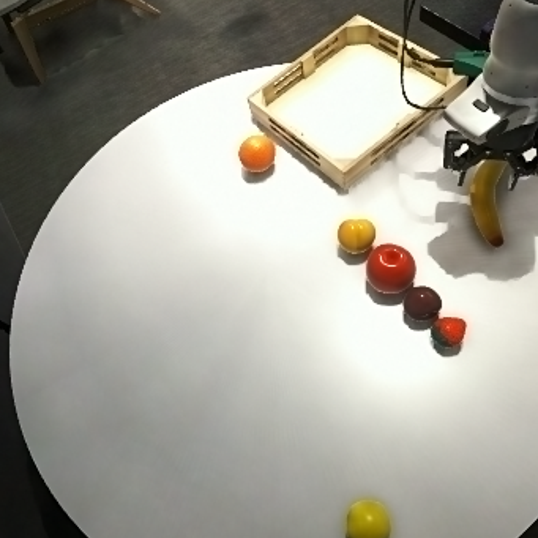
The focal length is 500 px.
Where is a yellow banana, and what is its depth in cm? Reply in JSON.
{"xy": [486, 191], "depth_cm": 79.5}
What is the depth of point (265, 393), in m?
0.77
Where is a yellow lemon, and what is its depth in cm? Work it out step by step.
Pixel: (373, 532)
Edges: (345, 525), (390, 525)
Size in the image = 390 − 345 = 45 px
Physical size ≈ 5.3 cm
Distance from the camera = focal length × physical size ÷ size in the image = 500 × 5.3 ÷ 45 = 58.9 cm
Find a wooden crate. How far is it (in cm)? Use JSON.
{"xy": [358, 101], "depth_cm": 99.6}
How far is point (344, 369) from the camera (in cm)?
75.4
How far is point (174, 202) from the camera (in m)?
1.00
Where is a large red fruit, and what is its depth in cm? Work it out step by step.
Pixel: (390, 264)
Edges: (366, 268), (416, 268)
Size in the image = 416 − 366 = 50 px
Physical size ≈ 7.2 cm
Distance from the camera = focal length × physical size ÷ size in the image = 500 × 7.2 ÷ 50 = 72.0 cm
